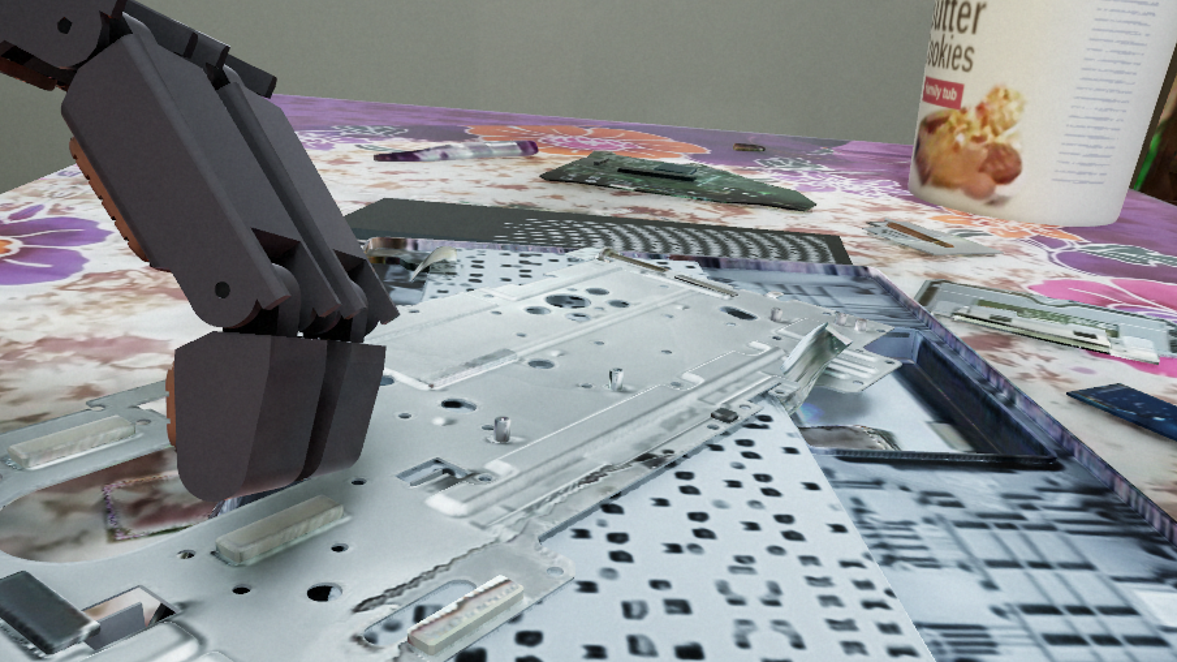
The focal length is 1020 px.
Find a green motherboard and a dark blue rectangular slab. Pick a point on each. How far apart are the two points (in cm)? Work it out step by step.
Green motherboard: pixel (578, 172), depth ≈ 71.8 cm
Dark blue rectangular slab: pixel (1163, 422), depth ≈ 36.7 cm
Gap across the image ≈ 29.0 cm
Depth gap = 71.8 - 36.7 = 35.1 cm
Straight-line distance = √(gap across the image² + depth gap²) = √(29.0² + 35.1²) = 45.5 cm
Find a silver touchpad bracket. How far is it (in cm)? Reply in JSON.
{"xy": [1026, 306], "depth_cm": 50.1}
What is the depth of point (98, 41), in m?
0.152
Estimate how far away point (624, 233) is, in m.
0.532
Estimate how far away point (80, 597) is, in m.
0.178
